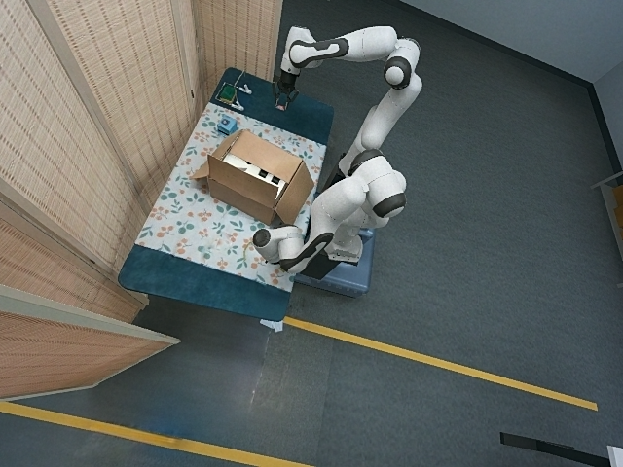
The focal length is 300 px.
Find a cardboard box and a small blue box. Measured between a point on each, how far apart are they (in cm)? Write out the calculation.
Cardboard box: pixel (262, 197), depth ≈ 125.5 cm
Small blue box: pixel (224, 129), depth ≈ 154.8 cm
Gap across the image ≈ 46.1 cm
Depth gap = 154.8 − 125.5 = 29.3 cm
Distance = √(gap across the image² + depth gap²) = √(46.1² + 29.3²) = 54.6 cm
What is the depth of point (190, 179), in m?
1.453
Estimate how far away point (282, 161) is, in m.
1.422
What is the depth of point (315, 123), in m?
1.805
